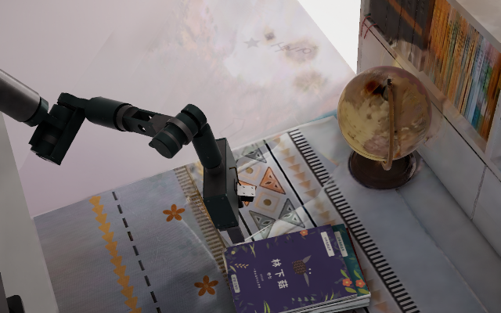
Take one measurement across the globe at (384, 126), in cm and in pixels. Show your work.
Actual size ≈ 18.2 cm
Opposite edges: (337, 111), (423, 140)
Apparent size = √((423 - 337)² + (140 - 111)²) = 91 px
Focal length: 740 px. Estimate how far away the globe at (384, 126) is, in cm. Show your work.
Distance from the camera = focal length × actual size / apparent size = 740 × 18.2 / 91 = 148.0 cm
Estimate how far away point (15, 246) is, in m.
2.486
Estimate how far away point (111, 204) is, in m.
1.647
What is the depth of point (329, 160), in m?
1.696
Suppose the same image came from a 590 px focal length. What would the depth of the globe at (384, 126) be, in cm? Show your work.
Distance from the camera = focal length × actual size / apparent size = 590 × 18.2 / 91 = 118.0 cm
